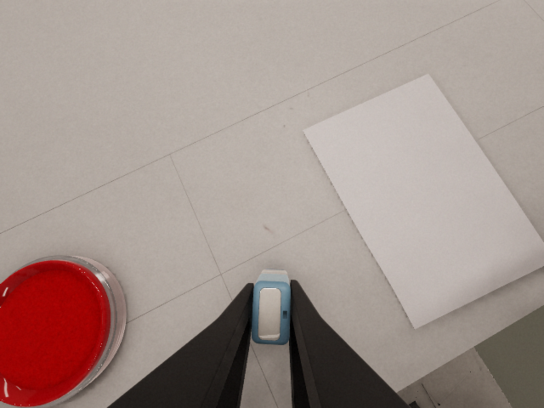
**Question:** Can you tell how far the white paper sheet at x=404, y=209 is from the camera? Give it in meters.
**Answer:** The white paper sheet at x=404, y=209 sits about 0.150 m away.

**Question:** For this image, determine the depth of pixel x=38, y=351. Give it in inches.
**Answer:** The depth is 5.1 in.

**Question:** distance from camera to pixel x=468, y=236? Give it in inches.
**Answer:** About 5.7 in from the camera.

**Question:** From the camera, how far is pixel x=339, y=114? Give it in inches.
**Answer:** Pixel x=339, y=114 sits about 6.5 in away.

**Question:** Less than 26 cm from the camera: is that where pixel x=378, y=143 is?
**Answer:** Yes.

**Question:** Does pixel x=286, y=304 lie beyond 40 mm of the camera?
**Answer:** Yes.

